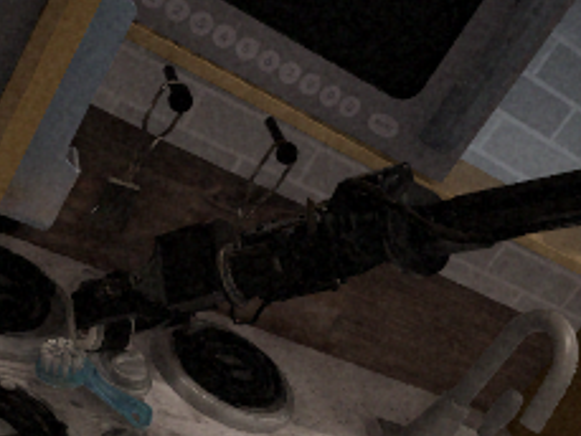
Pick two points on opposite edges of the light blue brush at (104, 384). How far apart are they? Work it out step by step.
True size ≈ 9.1 cm
Opposite edges: (40, 353), (152, 407)
Apparent size = sqrt((152 - 40)^2 + (407 - 353)^2) = 124 px
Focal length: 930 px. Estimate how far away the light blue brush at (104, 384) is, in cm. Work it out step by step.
Distance = focal length * true size / apparent size = 930 * 9.1 / 124 = 68.2 cm
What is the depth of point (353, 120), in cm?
61.7
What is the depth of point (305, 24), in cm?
57.6
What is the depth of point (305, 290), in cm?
56.1
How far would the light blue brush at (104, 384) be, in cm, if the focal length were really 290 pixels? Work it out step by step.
Distance = focal length * true size / apparent size = 290 * 9.1 / 124 = 21.3 cm
